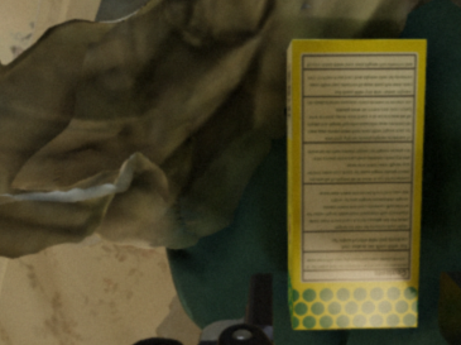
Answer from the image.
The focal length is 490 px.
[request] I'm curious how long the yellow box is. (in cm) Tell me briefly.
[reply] Lengthwise, the yellow box comes in at around 10.0 cm.
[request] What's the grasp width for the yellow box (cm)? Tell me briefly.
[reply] The width across the yellow box works out to 4.6 cm.
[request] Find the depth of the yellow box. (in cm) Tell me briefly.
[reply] The z-distance from the camera to the yellow box is 16.8 cm.
